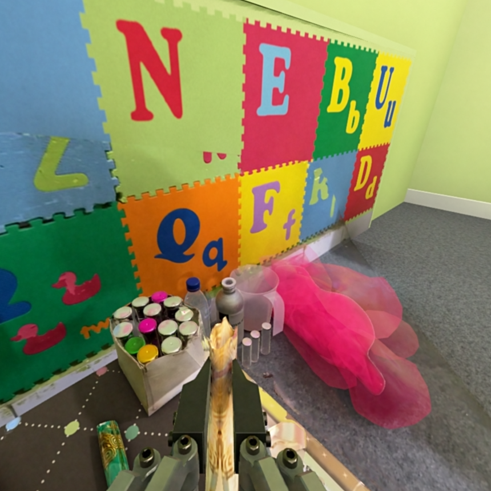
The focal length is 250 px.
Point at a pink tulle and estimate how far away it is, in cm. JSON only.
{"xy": [349, 317], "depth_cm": 58.4}
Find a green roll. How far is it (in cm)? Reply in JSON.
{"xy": [113, 439], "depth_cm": 25.2}
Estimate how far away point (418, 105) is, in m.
1.293
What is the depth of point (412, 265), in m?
1.012
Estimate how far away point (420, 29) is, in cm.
102.7
